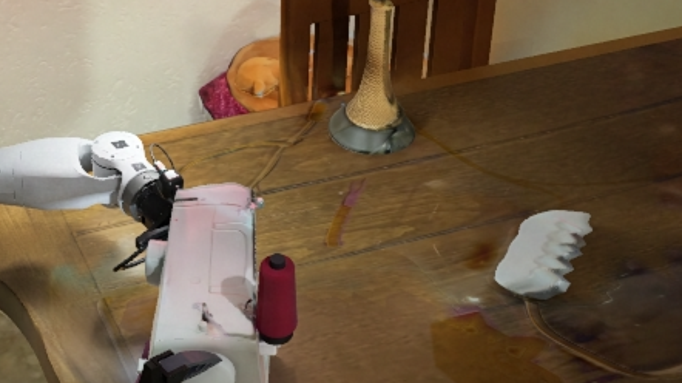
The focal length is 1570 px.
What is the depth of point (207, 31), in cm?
335.0
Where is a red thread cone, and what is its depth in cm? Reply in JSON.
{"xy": [276, 317], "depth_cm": 187.9}
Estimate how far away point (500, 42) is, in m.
3.643
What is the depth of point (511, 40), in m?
3.651
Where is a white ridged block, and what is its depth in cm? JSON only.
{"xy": [556, 230], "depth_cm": 245.7}
